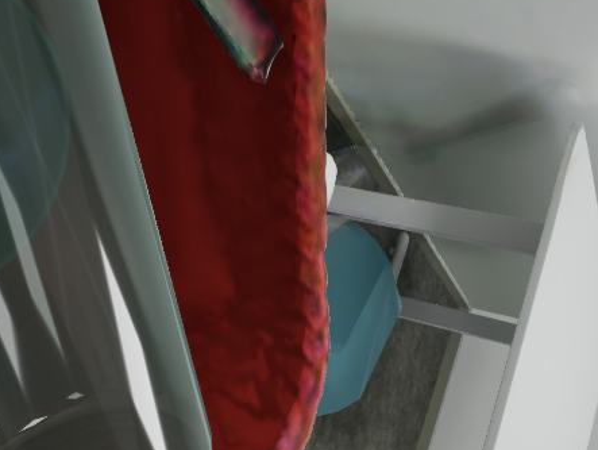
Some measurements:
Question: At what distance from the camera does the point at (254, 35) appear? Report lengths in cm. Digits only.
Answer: 17.0

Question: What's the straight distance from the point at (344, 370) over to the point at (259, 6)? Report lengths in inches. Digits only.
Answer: 66.3

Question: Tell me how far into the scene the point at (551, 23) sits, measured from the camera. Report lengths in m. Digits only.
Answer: 1.514

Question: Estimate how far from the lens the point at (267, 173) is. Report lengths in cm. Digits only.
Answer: 25.9

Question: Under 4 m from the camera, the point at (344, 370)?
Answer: yes

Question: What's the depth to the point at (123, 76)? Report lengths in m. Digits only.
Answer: 0.259

